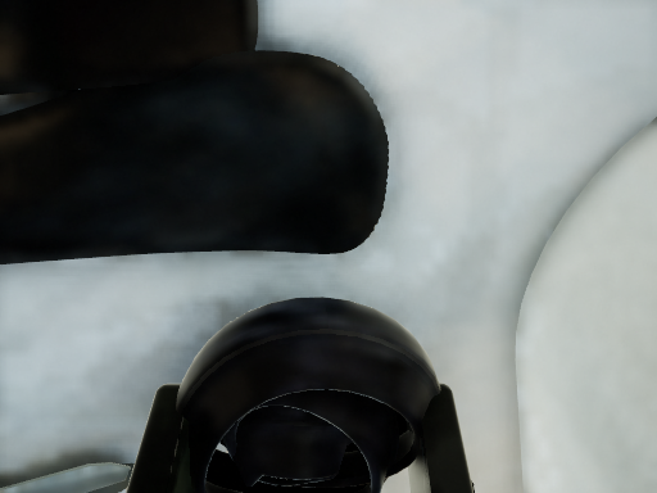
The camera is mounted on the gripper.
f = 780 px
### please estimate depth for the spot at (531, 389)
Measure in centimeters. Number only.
16.7

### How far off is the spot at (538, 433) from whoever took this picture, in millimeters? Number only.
171

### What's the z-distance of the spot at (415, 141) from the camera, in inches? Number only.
5.4

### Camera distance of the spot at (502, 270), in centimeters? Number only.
15.8

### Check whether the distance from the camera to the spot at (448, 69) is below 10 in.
yes

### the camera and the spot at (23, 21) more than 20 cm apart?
no

